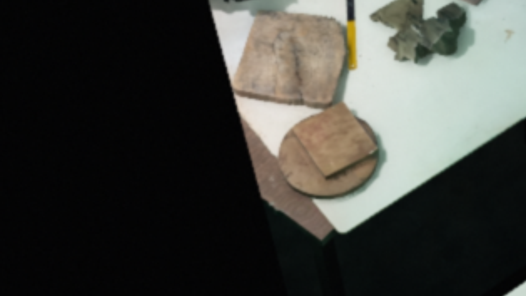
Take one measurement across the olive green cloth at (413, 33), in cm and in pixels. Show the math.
Physical span ~ 22.9 cm
Edge pixels: (389, 48), (458, 6)
Apparent span = sqrt((458 - 389)**2 + (48 - 6)**2) = 81 px
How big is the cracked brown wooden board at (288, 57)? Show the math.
Physical span ~ 28.8 cm
Edge pixels: (244, 51), (345, 65)
Apparent span = sqrt((345 - 244)**2 + (65 - 51)**2) = 102 px
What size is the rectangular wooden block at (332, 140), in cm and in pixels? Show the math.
Physical span ~ 16.0 cm
Edge pixels: (310, 156), (359, 123)
Apparent span = sqrt((359 - 310)**2 + (156 - 123)**2) = 59 px
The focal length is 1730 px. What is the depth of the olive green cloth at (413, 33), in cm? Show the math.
Depth = focal length * physical span / apparent span = 1730 * 22.9 / 81 = 489.1 cm
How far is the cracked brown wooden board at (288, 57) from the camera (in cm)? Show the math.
Depth = focal length * physical span / apparent span = 1730 * 28.8 / 102 = 488.5 cm
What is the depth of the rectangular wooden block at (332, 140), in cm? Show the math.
Depth = focal length * physical span / apparent span = 1730 * 16.0 / 59 = 469.2 cm
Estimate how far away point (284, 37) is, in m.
4.768
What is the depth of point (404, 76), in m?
4.692
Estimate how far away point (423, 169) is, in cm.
450.6
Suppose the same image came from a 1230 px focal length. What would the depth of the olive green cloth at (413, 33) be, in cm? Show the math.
Depth = focal length * physical span / apparent span = 1230 * 22.9 / 81 = 347.7 cm
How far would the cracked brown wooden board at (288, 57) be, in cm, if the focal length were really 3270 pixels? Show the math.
Depth = focal length * physical span / apparent span = 3270 * 28.8 / 102 = 923.3 cm
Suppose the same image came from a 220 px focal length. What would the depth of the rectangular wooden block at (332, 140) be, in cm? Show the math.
Depth = focal length * physical span / apparent span = 220 * 16.0 / 59 = 59.7 cm
